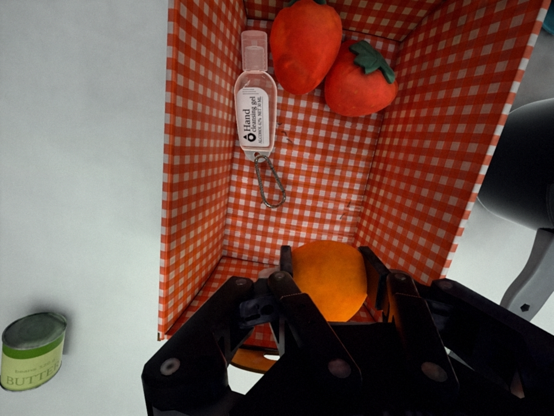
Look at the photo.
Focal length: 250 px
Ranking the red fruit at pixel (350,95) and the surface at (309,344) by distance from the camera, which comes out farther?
The red fruit at pixel (350,95)
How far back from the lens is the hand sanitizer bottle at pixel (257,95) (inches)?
7 in
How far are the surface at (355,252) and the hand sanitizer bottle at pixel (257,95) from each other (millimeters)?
135 mm
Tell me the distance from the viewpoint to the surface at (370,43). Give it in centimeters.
20 cm
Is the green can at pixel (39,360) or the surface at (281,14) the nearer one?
The surface at (281,14)
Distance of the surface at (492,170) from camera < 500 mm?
Yes
